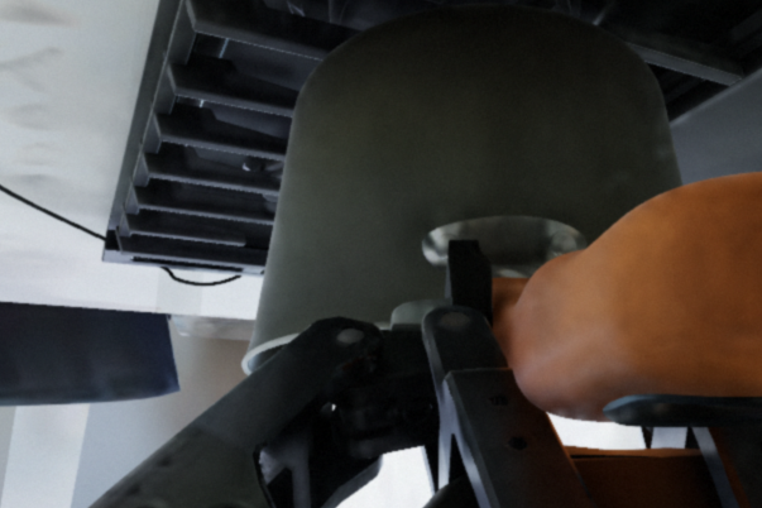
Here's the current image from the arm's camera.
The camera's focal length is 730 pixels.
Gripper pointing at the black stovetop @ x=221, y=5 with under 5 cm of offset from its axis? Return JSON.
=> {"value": false}
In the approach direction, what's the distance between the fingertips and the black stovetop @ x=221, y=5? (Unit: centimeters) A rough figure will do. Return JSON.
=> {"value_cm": 17}
